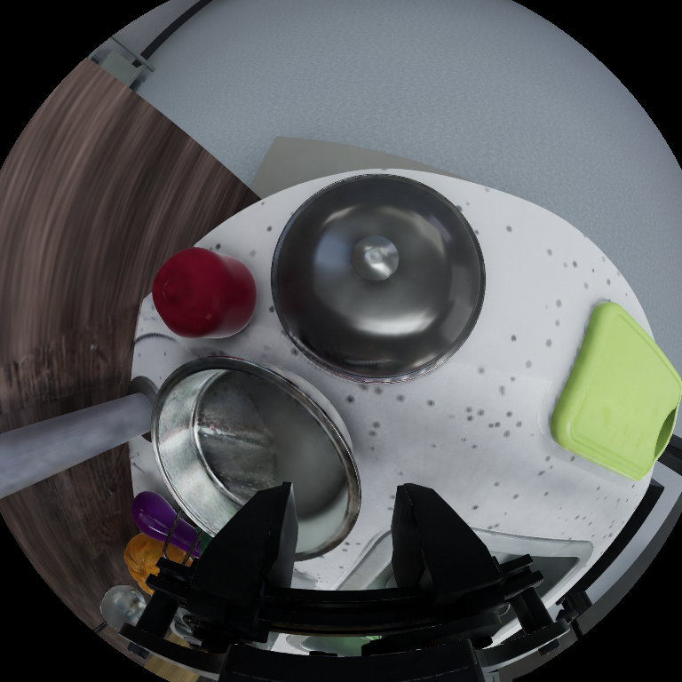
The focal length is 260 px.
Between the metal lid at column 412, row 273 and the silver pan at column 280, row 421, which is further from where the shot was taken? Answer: The silver pan.
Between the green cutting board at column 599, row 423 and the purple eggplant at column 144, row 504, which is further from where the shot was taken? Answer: The purple eggplant.
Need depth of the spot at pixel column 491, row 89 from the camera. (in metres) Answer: 0.521 metres.
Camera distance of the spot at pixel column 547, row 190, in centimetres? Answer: 53.5 centimetres.
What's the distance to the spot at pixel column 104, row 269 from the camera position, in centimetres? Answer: 9.4 centimetres.
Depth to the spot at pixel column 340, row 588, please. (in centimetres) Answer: 11.7 centimetres.
